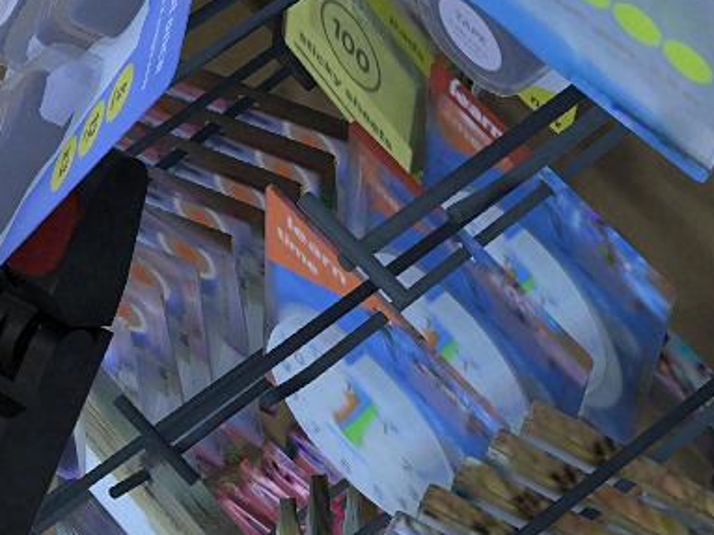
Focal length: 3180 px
[request] At what distance from the camera does the spot at pixel (323, 45) appear? [mm] Answer in JSON.
[reply] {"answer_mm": 1166}
[request] In terms of depth, which comes first from the camera: the spot at pixel (99, 99) or the spot at pixel (291, 178)? Answer in JSON.
[reply] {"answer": "spot at pixel (99, 99)"}
[request] Straight-line distance, the spot at pixel (99, 99) to the spot at pixel (291, 178)? [mm] Answer in JSON.
[reply] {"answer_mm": 438}
[request] Give the depth of the spot at pixel (265, 161) relative to the camera. [mm] Answer in JSON.
[reply] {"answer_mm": 1275}
[request] Measure the spot at pixel (265, 161) to the spot at pixel (558, 356), straight line. [mm] Answer in JSON.
[reply] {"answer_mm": 278}
[request] How far from the camera would you say the spot at pixel (390, 306) is? [mm] Answer in JSON.
[reply] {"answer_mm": 1012}
[request] Let me know whether the spot at pixel (558, 356) is farther from the camera than 700mm. Answer in JSON.
[reply] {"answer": true}
